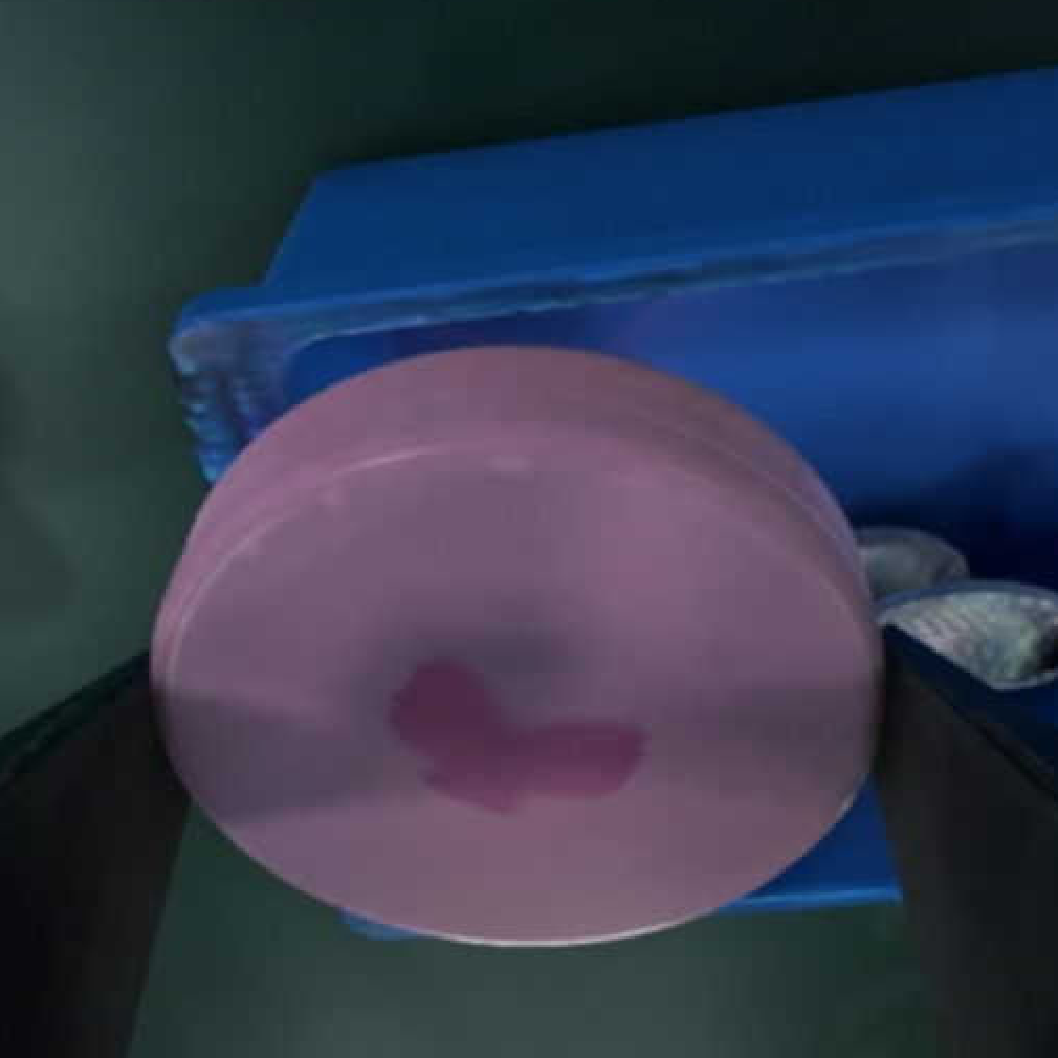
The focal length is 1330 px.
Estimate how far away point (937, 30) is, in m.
0.207
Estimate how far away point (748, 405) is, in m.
0.245
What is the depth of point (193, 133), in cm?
22.3
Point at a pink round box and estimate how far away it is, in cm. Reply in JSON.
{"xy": [350, 656], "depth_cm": 12.9}
